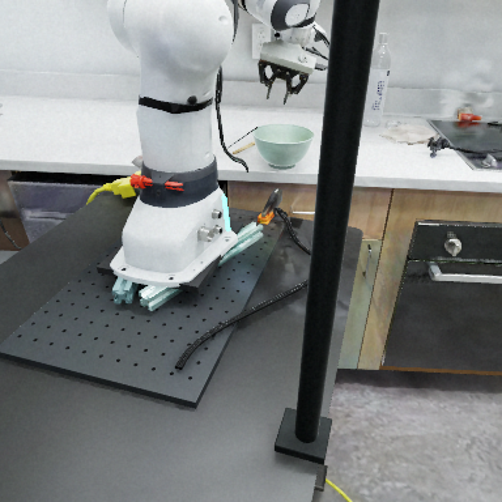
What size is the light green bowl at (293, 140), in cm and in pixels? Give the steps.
Real span ≈ 13.7 cm
Edges: (256, 147), (309, 147)
Span in pixels = 309 - 256 = 53 px
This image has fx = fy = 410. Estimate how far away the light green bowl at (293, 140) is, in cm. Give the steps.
Depth = focal length * real span / span in pixels = 410 * 13.7 / 53 = 106.0 cm
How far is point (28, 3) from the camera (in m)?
1.460
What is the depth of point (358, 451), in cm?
136.8
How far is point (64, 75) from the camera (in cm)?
157.1
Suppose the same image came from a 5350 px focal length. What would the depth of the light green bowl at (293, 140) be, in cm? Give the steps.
Depth = focal length * real span / span in pixels = 5350 * 13.7 / 53 = 1382.9 cm
